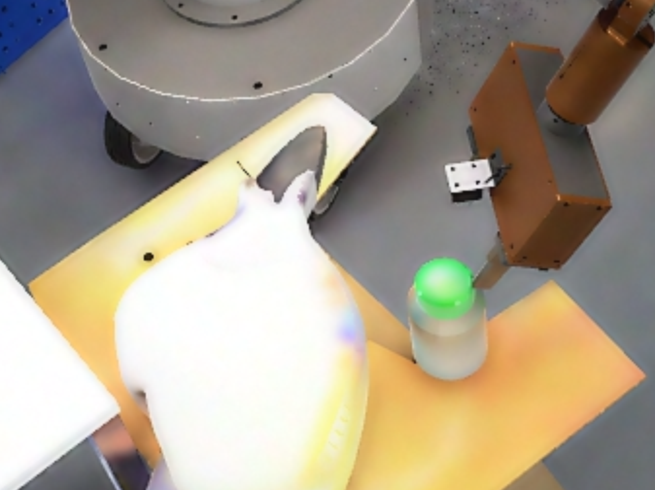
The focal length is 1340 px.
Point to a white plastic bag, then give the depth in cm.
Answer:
(234,409), 110.9 cm

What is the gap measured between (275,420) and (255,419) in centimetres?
1.6

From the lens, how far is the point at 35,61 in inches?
92.30

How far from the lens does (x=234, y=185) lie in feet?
4.66

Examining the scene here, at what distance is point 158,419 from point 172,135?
810 mm

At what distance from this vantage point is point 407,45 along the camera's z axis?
1908 mm

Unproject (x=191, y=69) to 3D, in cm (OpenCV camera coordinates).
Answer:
(-18.8, -24.4, 183.8)

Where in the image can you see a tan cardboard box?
(444, 489)

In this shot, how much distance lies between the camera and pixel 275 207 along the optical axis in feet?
3.87

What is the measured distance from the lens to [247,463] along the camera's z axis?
3.605 feet

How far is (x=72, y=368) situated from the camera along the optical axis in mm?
1165

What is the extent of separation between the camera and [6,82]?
2323 mm

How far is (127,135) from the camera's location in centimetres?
204.9

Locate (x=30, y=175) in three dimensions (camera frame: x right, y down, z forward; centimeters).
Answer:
(-49.6, -11.4, 219.7)

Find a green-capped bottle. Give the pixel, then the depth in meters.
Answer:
(453, 350), 1.215 meters
